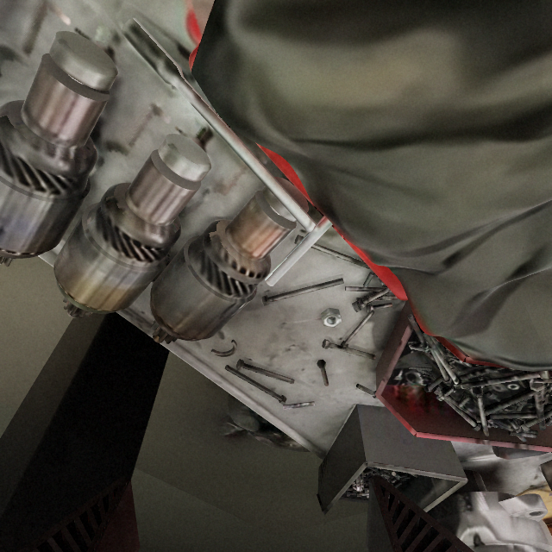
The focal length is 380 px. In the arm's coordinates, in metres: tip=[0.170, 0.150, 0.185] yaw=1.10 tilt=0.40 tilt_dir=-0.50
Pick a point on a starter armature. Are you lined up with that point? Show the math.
Starter armature: at (223, 256)
Where the gripper would land: (266, 248)
Offset right in the image ≈ -0.025 m
Offset up in the image ≈ -0.001 m
Image right, in the arm's axes = (cos(yaw), sin(yaw)) = (cos(1.10), sin(1.10)) = (0.454, 0.891)
Image up, in the arm's axes = (-sin(yaw), cos(yaw)) = (-0.891, 0.454)
Move = offset right × image right + offset up × image up = -0.025 × (0.454, 0.891) + (-0.001) × (-0.891, 0.454) = (-0.010, -0.023) m
Target = tip + move = (0.170, 0.150) + (-0.010, -0.023) = (0.160, 0.127) m
Distance to move = √((-0.010)² + (-0.023)²) = 0.025 m
Lined up (within 0.02 m)? 0.025 ≥ 0.02, so no
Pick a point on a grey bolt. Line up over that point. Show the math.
Grey bolt: at (269, 373)
Where the gripper would land: (266, 248)
Offset right in the image ≈ -0.001 m
Offset up in the image ≈ -0.170 m
Image right, in the arm's axes = (cos(yaw), sin(yaw)) = (cos(1.10), sin(1.10)) = (0.454, 0.891)
Image up, in the arm's axes = (-sin(yaw), cos(yaw)) = (-0.891, 0.454)
Move = offset right × image right + offset up × image up = -0.001 × (0.454, 0.891) + (-0.170) × (-0.891, 0.454) = (0.151, -0.078) m
Target = tip + move = (0.170, 0.150) + (0.151, -0.078) = (0.321, 0.072) m
Distance to move = √(0.151² + (-0.078)²) = 0.170 m
Lined up before moving (within 0.02 m)? 0.170 ≥ 0.02, so no
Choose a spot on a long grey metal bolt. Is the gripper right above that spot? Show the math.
Long grey metal bolt: at (280, 399)
Where the gripper would land: (266, 248)
Offset right in the image ≈ 0.010 m
Offset up in the image ≈ -0.210 m
Image right, in the arm's axes = (cos(yaw), sin(yaw)) = (cos(1.10), sin(1.10)) = (0.454, 0.891)
Image up, in the arm's axes = (-sin(yaw), cos(yaw)) = (-0.891, 0.454)
Move = offset right × image right + offset up × image up = 0.010 × (0.454, 0.891) + (-0.210) × (-0.891, 0.454) = (0.192, -0.086) m
Target = tip + move = (0.170, 0.150) + (0.192, -0.086) = (0.362, 0.064) m
Distance to move = √(0.192² + (-0.086)²) = 0.210 m
Lined up (within 0.02 m)? 0.210 ≥ 0.02, so no
